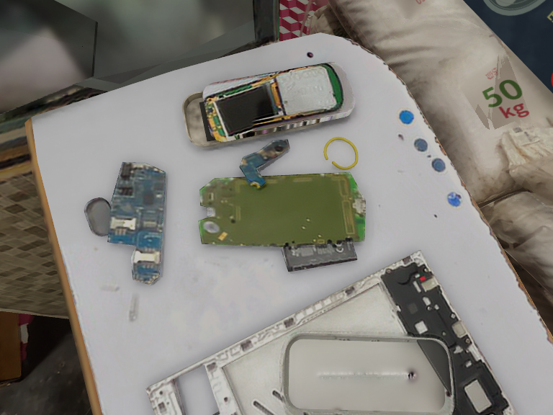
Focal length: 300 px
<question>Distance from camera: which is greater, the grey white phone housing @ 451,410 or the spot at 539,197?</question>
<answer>the spot at 539,197</answer>
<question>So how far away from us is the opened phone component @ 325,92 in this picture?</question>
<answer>9.7 inches</answer>
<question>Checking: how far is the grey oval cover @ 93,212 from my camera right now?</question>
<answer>8.9 inches</answer>
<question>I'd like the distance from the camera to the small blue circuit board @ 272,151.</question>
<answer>9.5 inches</answer>
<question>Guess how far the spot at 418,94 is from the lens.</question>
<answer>27.9 inches</answer>
